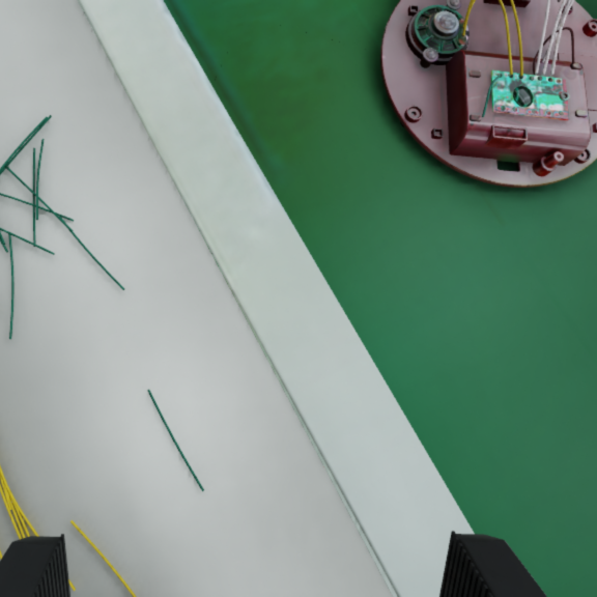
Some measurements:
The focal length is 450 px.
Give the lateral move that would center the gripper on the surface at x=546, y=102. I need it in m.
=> Right: 0.136 m.
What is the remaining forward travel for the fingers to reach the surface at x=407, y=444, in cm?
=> 9.0 cm.
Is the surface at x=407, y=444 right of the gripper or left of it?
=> Right.
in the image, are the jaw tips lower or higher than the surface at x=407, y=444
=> Lower.
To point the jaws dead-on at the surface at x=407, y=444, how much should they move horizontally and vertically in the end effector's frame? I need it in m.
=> Right: 0.065 m, down: 0.035 m.
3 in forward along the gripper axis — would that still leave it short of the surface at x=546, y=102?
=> Yes.
